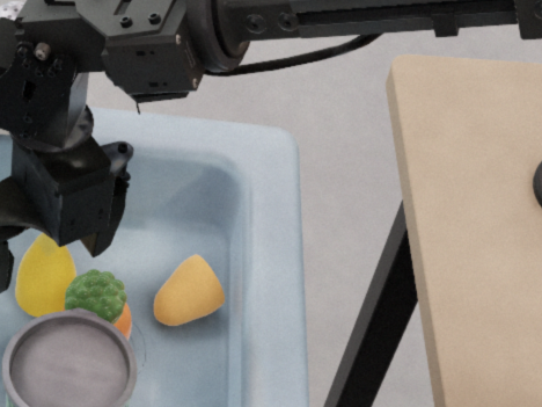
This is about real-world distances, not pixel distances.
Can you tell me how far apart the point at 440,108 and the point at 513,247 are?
13.1cm

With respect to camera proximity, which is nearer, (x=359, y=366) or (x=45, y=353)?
(x=45, y=353)

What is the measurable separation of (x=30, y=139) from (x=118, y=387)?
126mm

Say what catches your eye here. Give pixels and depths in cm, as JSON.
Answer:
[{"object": "orange yellow toy food", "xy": [191, 282], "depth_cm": 68.4}]

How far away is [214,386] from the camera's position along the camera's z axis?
67.9 cm

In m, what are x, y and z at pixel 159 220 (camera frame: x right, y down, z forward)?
(-0.065, 0.010, 0.740)

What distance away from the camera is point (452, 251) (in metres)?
0.867

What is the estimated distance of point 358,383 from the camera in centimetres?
124.5

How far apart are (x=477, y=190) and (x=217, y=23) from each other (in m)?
0.438

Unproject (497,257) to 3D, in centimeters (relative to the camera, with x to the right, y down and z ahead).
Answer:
(15.2, 3.7, 87.0)

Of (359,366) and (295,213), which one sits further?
(359,366)

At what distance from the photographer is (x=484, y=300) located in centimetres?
84.5

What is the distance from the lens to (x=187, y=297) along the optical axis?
0.683m

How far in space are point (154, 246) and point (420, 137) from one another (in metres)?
0.273

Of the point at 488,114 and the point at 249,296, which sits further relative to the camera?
the point at 488,114

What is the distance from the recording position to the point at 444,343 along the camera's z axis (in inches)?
32.18

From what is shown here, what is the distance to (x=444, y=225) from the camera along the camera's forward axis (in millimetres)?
880

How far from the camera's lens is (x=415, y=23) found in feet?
1.610
